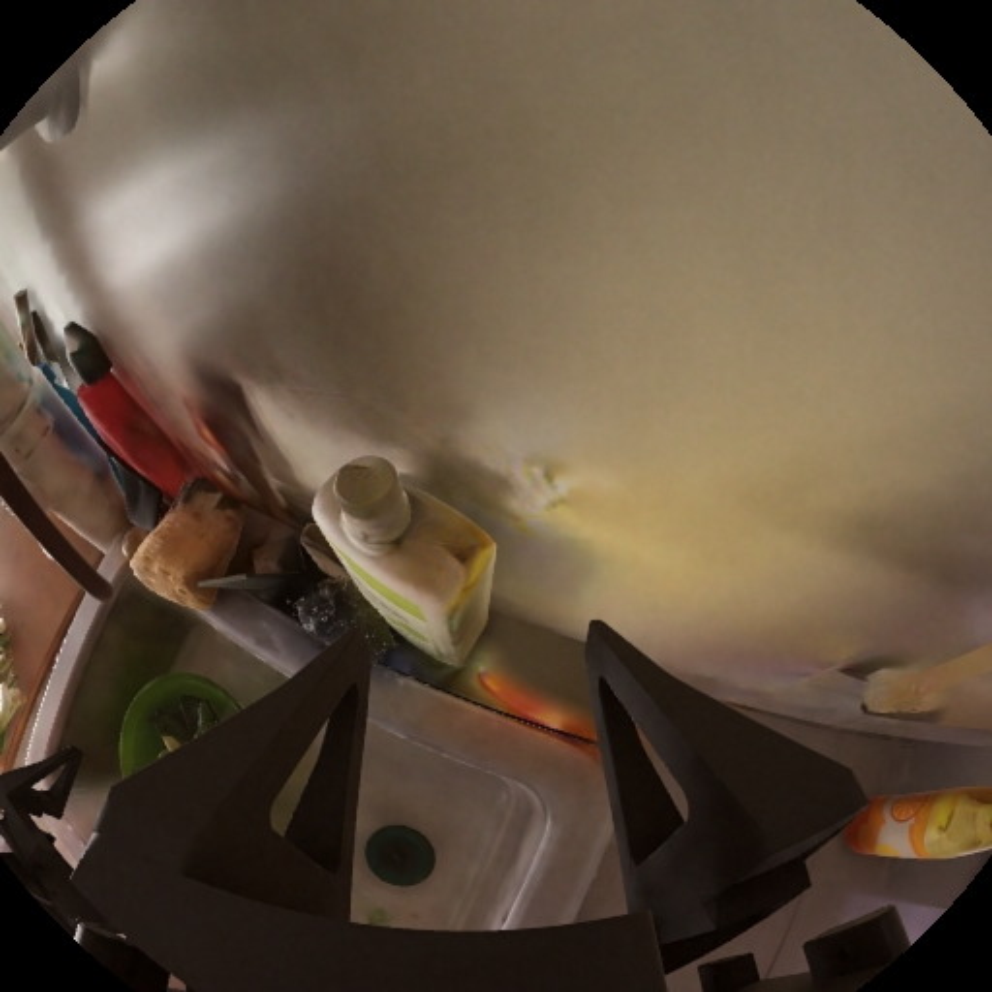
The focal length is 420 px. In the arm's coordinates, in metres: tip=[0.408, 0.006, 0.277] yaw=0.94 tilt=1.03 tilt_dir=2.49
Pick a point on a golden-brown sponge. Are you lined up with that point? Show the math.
Golden-brown sponge: pixel (159, 564)
Spot straight below the gripper: (475, 701)
Error right in the picture ≈ -0.228 m
Error up in the picture ≈ 0.069 m
Picture right, in the arm's axes = (cos(yaw), sin(yaw)) = (cos(0.94), sin(0.94)) = (0.590, 0.808)
Picture up, in the arm's axes = (-sin(yaw), cos(yaw)) = (-0.808, 0.590)
Move = error right × picture right + error up × picture up = -0.228 × (0.590, 0.808) + 0.069 × (-0.808, 0.590) = (-0.190, -0.144) m
Target = tip + move = (0.408, 0.006) + (-0.190, -0.144) = (0.218, -0.138) m
Length of the move = √((-0.190)² + (-0.144)²) = 0.238 m
Lined up (within 0.02 m)? 0.238 ≥ 0.02, so no
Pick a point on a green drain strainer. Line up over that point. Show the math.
Green drain strainer: pixel (409, 849)
Spot straight below the gripper: (475, 701)
Error right in the picture ≈ -0.069 m
Error up in the picture ≈ -0.148 m
Picture right, in the arm's axes = (cos(yaw), sin(yaw)) = (cos(0.94), sin(0.94)) = (0.590, 0.808)
Picture up, in the arm's axes = (-sin(yaw), cos(yaw)) = (-0.808, 0.590)
Move = error right × picture right + error up × picture up = -0.069 × (0.590, 0.808) + (-0.148) × (-0.808, 0.590) = (0.079, -0.143) m
Target = tip + move = (0.408, 0.006) + (0.079, -0.143) = (0.487, -0.137) m
Length of the move = √(0.079² + (-0.143)²) = 0.163 m
Lined up before the move (within 0.02 m)? 0.163 ≥ 0.02, so no
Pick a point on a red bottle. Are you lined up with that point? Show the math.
Red bottle: pixel (159, 462)
Spot straight below the gripper: (475, 701)
Error right in the picture ≈ -0.270 m
Error up in the picture ≈ 0.163 m
Picture right, in the arm's axes = (cos(yaw), sin(yaw)) = (cos(0.94), sin(0.94)) = (0.590, 0.808)
Picture up, in the arm's axes = (-sin(yaw), cos(yaw)) = (-0.808, 0.590)
Move = error right × picture right + error up × picture up = -0.270 × (0.590, 0.808) + 0.163 × (-0.808, 0.590) = (-0.291, -0.122) m
Target = tip + move = (0.408, 0.006) + (-0.291, -0.122) = (0.117, -0.116) m
Length of the move = √((-0.291)² + (-0.122)²) = 0.316 m
Lined up (within 0.02 m)? 0.316 ≥ 0.02, so no
